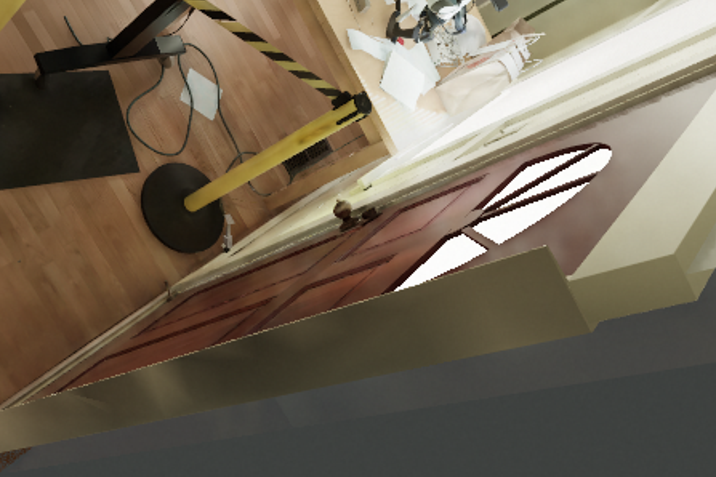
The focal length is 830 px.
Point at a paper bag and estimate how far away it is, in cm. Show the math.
Location: (468, 84)
Edge pixels: (442, 101), (528, 43)
Size in the image = √((528 - 442)² + (101 - 43)²) = 104 px
Physical size ≈ 37.3 cm
Distance = focal length · physical size / size in the image = 830 · 37.3 / 104 = 297.7 cm
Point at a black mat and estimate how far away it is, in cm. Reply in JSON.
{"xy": [74, 124], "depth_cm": 291.8}
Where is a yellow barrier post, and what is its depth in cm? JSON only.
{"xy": [185, 205], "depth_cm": 306.7}
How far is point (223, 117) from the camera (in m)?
3.379
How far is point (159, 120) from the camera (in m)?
3.165
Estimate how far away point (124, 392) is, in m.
1.582
